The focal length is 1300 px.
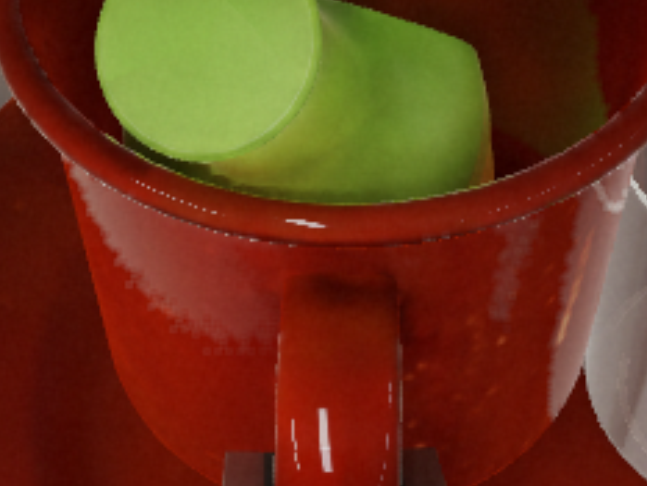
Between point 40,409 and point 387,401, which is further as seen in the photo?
point 40,409

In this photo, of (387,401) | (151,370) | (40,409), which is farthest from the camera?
(40,409)

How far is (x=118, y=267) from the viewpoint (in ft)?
0.558

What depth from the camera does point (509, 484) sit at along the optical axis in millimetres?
269

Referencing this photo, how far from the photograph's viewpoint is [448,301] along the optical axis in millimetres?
156

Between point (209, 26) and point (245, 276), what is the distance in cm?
4.2

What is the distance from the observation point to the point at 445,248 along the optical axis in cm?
14.7

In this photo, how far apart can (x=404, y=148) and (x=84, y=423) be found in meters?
0.151

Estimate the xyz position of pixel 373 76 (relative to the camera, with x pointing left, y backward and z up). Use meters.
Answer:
(-0.005, -0.143, 0.018)

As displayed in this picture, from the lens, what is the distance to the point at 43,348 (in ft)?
0.914

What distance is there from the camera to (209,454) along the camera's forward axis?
193 mm

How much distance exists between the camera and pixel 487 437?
18.8 centimetres

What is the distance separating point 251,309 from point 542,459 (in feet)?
0.437

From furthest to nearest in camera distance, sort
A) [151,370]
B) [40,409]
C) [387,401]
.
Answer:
[40,409] > [151,370] > [387,401]

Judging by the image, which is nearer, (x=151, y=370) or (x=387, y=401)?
(x=387, y=401)

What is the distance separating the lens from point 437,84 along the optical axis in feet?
0.485

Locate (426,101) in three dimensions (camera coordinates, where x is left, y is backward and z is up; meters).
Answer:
(-0.012, -0.147, 0.016)

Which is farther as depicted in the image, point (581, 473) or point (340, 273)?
point (581, 473)

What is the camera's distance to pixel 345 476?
135mm

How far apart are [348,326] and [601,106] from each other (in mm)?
75

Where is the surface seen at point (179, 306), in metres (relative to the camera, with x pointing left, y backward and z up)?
(0.018, -0.164, -0.008)

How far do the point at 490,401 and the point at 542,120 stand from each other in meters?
0.058

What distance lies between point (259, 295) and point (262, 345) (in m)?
0.011
